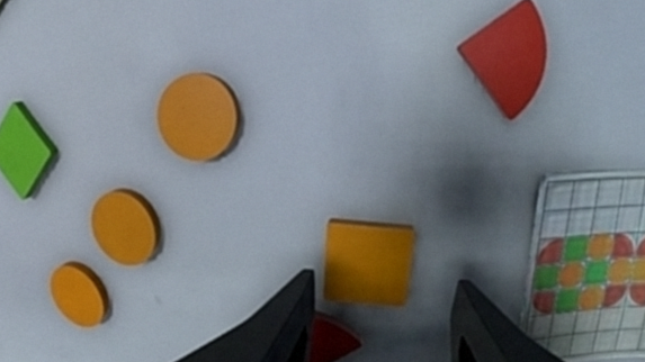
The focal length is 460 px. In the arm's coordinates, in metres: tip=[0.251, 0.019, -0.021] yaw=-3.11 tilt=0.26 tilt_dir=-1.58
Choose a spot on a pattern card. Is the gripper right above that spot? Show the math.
Pattern card: at (618, 283)
Where the gripper would land: (384, 264)
Gap right in the image: about 0.082 m
Gap up in the image: about -0.008 m
Image right, in the arm's axes = (cos(yaw), sin(yaw)) = (cos(-3.11), sin(-3.11)) = (-1.000, -0.032)
Image up, in the arm's axes = (-sin(yaw), cos(yaw)) = (0.032, -1.000)
Move = gap right * image right + gap up * image up = 0.082 * (-1.000, -0.032) + (-0.008) * (0.032, -1.000) = (-0.082, 0.005) m
New position = tip + move = (0.251, 0.019) + (-0.082, 0.005) = (0.169, 0.024) m
Distance to move = sqrt((-0.082)^2 + 0.005^2) = 0.082 m
Lined up (within 0.02 m)? 0.082 >= 0.02, so no
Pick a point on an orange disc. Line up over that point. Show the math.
Orange disc: at (127, 241)
Where the gripper would land: (384, 264)
Gap right in the image: about -0.083 m
Gap up in the image: about 0.000 m
Image right, in the arm's axes = (cos(yaw), sin(yaw)) = (cos(-3.11), sin(-3.11)) = (-1.000, -0.032)
Image up, in the arm's axes = (-sin(yaw), cos(yaw)) = (0.032, -1.000)
Move = gap right * image right + gap up * image up = -0.083 * (-1.000, -0.032) + 0.000 * (0.032, -1.000) = (0.083, 0.003) m
New position = tip + move = (0.251, 0.019) + (0.083, 0.003) = (0.334, 0.022) m
Distance to move = sqrt(0.083^2 + 0.003^2) = 0.083 m
Lined up to begin with (within 0.02 m)? 0.083 >= 0.02, so no
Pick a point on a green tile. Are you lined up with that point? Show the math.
Green tile: at (16, 148)
Where the gripper would land: (384, 264)
Gap right in the image: about -0.131 m
Gap up in the image: about 0.027 m
Image right, in the arm's axes = (cos(yaw), sin(yaw)) = (cos(-3.11), sin(-3.11)) = (-1.000, -0.032)
Image up, in the arm's axes = (-sin(yaw), cos(yaw)) = (0.032, -1.000)
Move = gap right * image right + gap up * image up = -0.131 * (-1.000, -0.032) + 0.027 * (0.032, -1.000) = (0.132, -0.023) m
New position = tip + move = (0.251, 0.019) + (0.132, -0.023) = (0.383, -0.004) m
Distance to move = sqrt(0.132^2 + (-0.023)^2) = 0.134 m
Lined up (within 0.02 m)? 0.134 >= 0.02, so no
